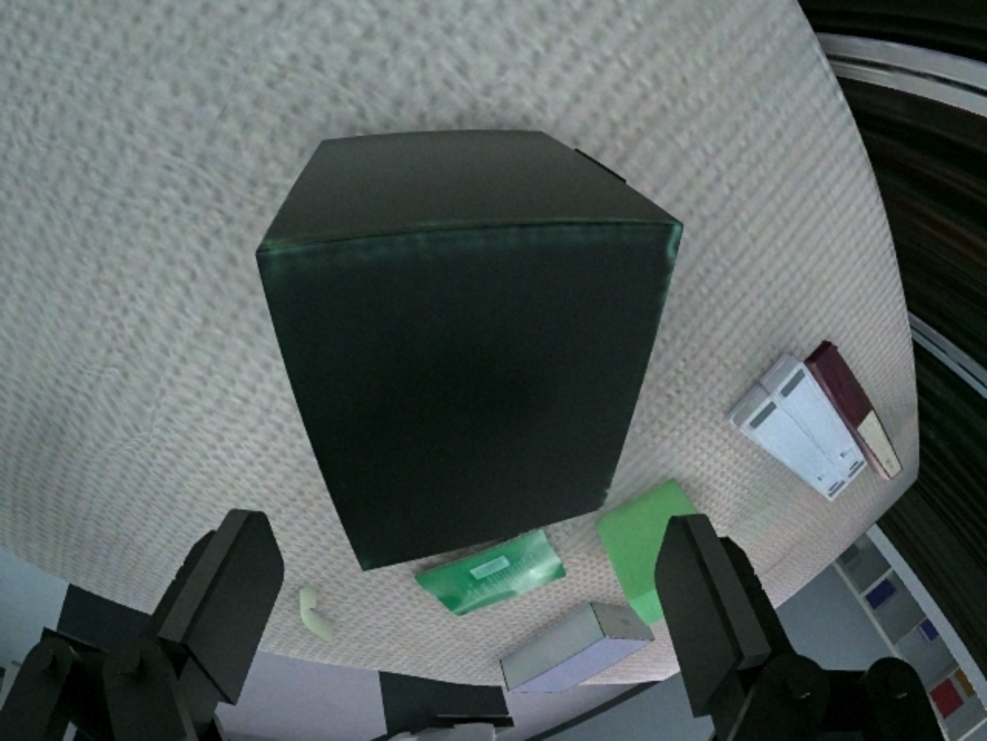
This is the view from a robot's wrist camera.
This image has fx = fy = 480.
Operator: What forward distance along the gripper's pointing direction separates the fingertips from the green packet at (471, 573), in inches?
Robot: Only counting the approach direction, the green packet at (471, 573) is forward of the fingertip plane by 5.8 in.
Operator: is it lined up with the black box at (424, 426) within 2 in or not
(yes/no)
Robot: Yes
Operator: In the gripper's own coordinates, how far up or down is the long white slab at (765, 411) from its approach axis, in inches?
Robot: The TCP, moving up or down in the gripper's frame to center on the long white slab at (765, 411), needs to go 2.7 in down.
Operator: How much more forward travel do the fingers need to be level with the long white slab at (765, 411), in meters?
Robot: Along the gripper's pointing direction, the long white slab at (765, 411) lies ahead of the fingertips by 0.165 m.
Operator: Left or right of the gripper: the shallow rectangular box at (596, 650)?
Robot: Relative to the end effector, the shallow rectangular box at (596, 650) falls on the right.
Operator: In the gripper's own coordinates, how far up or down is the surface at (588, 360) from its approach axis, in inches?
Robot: In the gripper's own frame, the vertical correction needed to align with the surface at (588, 360) is 1.2 in up.
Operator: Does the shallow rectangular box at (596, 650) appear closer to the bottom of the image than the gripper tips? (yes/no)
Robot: Yes.
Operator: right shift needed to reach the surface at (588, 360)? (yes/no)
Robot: Yes
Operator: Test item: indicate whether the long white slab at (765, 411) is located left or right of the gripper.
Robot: In this image, the long white slab at (765, 411) sits on the gripper's right.
